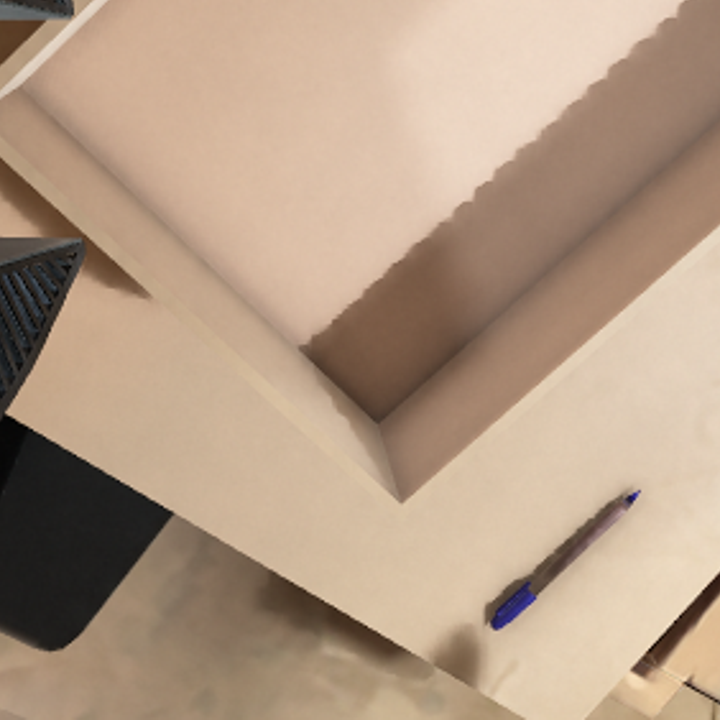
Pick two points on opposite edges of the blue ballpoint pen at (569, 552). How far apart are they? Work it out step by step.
Actual size ≈ 12.4 cm
Edge pixels: (492, 627), (629, 495)
Apparent size = √((629 − 492)² + (627 − 495)²) = 190 px
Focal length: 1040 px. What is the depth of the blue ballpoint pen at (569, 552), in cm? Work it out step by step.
Depth = focal length × actual size / apparent size = 1040 × 12.4 / 190 = 67.9 cm
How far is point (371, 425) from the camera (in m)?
0.499
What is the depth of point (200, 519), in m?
0.627
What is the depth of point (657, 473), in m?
0.676
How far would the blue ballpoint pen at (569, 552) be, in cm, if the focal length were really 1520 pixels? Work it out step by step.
Depth = focal length × actual size / apparent size = 1520 × 12.4 / 190 = 99.2 cm
